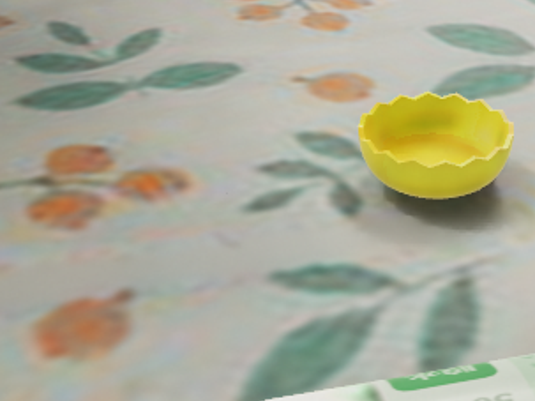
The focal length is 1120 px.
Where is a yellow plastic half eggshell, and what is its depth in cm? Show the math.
Position in the image: (467, 133)
Edges: (360, 144), (512, 144)
Size in pixels = 512 - 360 = 152 px
True size: about 4.5 cm
Depth = focal length * true size / size in pixels = 1120 * 4.5 / 152 = 33.2 cm
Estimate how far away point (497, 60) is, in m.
0.437
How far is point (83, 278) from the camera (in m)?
0.303
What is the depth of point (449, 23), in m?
0.470
